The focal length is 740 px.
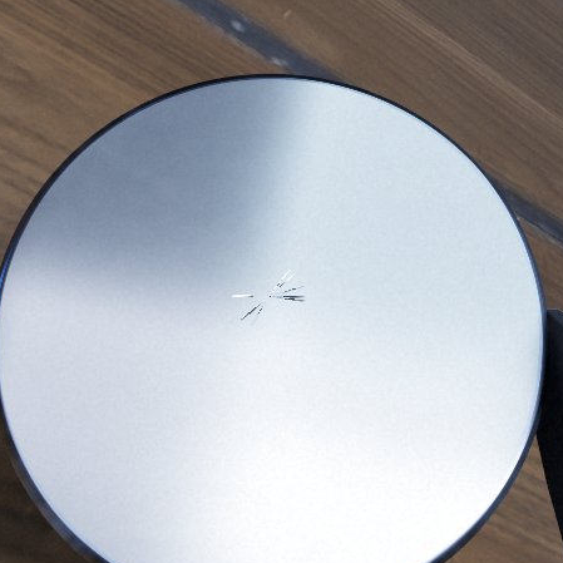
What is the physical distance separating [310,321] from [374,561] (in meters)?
0.032

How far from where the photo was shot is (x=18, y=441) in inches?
4.03

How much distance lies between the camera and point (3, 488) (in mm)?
178

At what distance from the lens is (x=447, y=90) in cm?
37.4

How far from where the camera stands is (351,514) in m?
0.101

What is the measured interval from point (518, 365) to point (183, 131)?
0.063 meters

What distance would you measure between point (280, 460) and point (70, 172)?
55 millimetres

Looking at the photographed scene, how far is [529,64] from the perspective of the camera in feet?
1.457

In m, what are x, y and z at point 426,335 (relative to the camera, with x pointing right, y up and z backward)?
(0.021, -0.007, -0.110)

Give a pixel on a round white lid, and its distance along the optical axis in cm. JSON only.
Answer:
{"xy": [317, 322], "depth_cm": 11.0}

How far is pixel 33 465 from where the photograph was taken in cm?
10.1

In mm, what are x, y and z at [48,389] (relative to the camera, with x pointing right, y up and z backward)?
(-33, -15, -105)

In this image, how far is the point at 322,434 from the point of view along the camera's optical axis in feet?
0.343

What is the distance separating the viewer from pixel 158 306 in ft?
0.361

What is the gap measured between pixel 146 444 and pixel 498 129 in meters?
0.327
